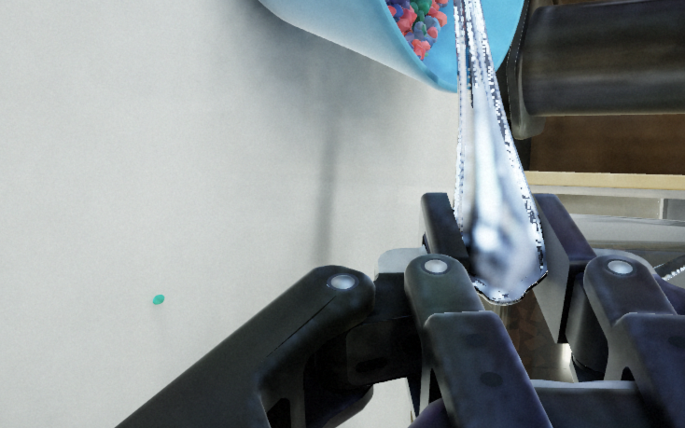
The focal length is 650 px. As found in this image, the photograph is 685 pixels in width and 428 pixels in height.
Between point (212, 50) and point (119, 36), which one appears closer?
point (119, 36)

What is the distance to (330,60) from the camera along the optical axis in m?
0.27

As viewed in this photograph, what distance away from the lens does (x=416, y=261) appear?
0.13 metres

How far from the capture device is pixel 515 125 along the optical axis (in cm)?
39.2

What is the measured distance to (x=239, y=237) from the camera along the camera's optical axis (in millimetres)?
229

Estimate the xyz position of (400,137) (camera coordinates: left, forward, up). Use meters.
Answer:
(-0.030, 0.330, 0.039)

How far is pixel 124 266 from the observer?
18.7cm

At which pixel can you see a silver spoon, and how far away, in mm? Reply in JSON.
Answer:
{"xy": [498, 182], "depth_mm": 160}

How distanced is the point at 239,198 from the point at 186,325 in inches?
1.88

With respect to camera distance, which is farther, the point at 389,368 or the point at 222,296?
the point at 222,296

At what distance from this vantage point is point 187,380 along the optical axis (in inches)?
3.71

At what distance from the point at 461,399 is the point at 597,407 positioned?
0.074 ft

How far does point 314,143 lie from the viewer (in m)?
0.26

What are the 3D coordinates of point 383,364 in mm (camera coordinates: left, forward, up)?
(-8, 123, -29)

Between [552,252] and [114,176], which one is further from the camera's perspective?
[114,176]

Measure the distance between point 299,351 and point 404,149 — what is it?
0.789 feet

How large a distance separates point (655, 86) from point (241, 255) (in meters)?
0.25

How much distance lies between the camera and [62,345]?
171 millimetres
